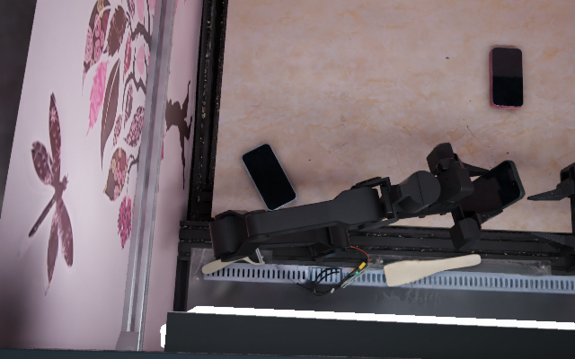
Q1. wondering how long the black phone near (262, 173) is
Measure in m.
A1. Estimated 0.14 meters.

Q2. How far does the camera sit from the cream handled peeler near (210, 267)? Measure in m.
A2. Its depth is about 1.48 meters.

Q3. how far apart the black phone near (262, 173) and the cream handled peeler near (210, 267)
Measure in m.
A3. It's about 0.24 meters.

